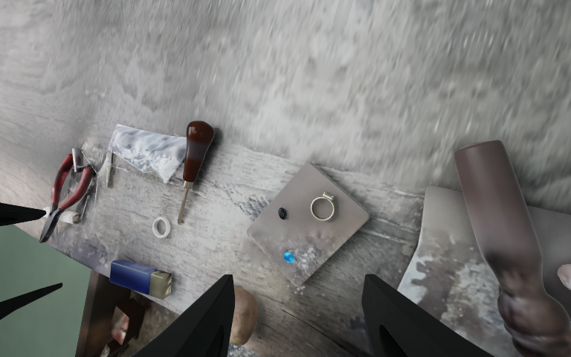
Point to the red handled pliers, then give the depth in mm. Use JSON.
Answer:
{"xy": [87, 172], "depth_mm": 262}

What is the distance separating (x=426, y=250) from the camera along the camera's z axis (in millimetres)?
143

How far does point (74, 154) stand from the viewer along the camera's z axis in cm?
27.5

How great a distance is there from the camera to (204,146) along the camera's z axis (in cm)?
19.9

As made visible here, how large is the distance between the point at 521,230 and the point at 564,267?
37mm

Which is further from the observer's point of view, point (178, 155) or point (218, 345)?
point (178, 155)

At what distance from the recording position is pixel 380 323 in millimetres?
66

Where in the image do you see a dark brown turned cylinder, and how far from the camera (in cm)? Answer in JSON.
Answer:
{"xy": [517, 236], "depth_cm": 11.0}

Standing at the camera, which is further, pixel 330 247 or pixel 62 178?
pixel 62 178

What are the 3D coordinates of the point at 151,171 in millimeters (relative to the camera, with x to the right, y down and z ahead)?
(-145, -8, 236)

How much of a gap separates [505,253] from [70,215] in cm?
40.7

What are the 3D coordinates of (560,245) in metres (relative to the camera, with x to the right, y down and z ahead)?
(0.152, 0.037, 0.121)

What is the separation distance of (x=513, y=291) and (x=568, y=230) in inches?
1.90

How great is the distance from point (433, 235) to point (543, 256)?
0.05 meters

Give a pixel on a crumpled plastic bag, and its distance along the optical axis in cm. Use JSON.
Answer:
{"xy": [131, 147], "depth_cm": 24.4}

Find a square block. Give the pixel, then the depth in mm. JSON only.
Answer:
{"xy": [324, 236], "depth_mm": 158}

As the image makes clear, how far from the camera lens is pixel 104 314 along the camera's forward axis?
0.34m

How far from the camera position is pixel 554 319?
0.340 feet

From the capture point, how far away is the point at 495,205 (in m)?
0.11

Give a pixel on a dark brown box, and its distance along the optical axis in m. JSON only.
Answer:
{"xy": [122, 323], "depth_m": 0.345}

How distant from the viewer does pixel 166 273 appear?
220 millimetres

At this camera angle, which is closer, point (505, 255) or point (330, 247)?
point (505, 255)

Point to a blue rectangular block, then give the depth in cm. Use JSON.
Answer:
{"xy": [154, 286], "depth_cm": 21.6}
